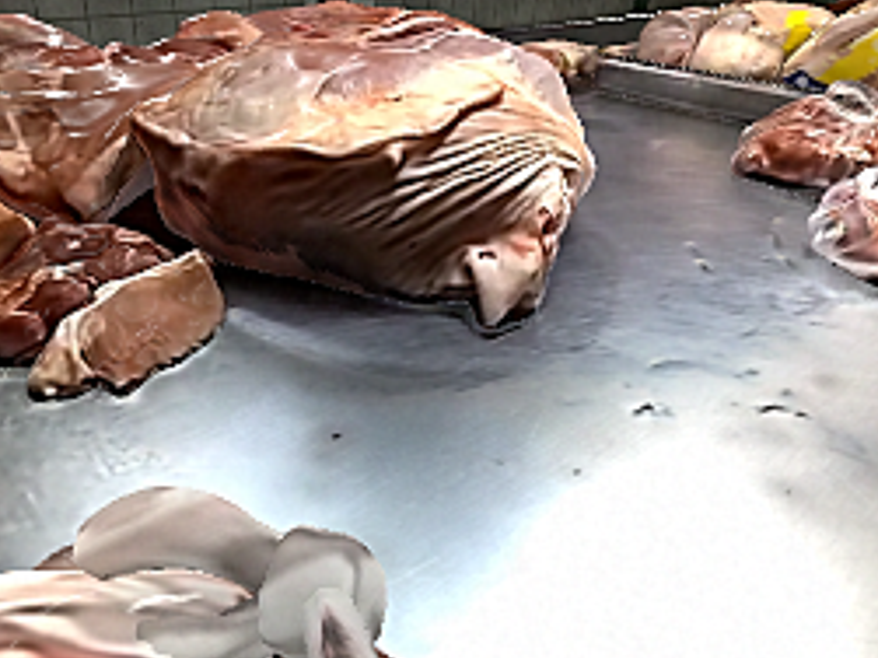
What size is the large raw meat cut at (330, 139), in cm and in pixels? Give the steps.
Real size ≈ 25.7 cm
Edges: (161, 95), (576, 204)
Size in the image = √((576 − 161)² + (204 − 95)²) = 429 px
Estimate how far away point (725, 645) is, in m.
0.226
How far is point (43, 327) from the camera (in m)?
0.350
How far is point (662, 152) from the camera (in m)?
0.702
